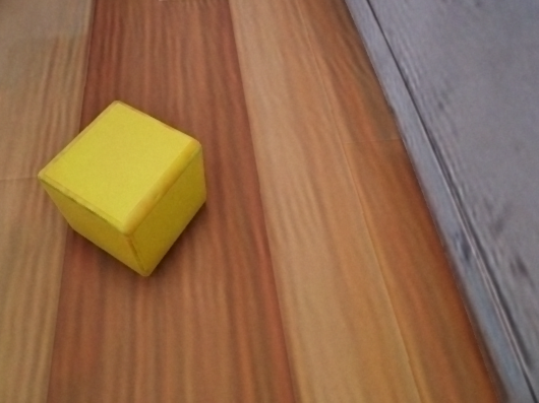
The breadth of the yellow cube is about 3.8 centimetres.
The z-distance from the camera to the yellow cube is 10.1 centimetres.
